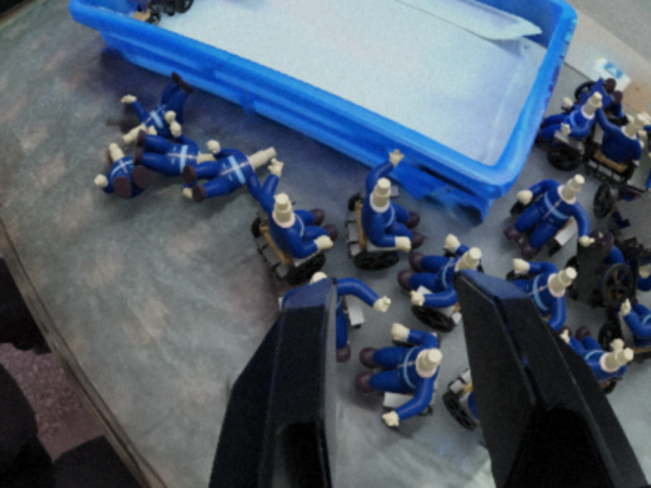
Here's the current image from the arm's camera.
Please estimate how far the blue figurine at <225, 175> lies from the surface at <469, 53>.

22.8 cm

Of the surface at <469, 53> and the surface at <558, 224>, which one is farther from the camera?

the surface at <469, 53>

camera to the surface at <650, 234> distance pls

22.6 cm

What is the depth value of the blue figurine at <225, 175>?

27.8 cm

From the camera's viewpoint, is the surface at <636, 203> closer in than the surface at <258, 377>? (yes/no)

no

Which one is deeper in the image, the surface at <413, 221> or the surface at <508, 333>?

the surface at <413, 221>

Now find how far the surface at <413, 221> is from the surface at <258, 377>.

21.0 cm

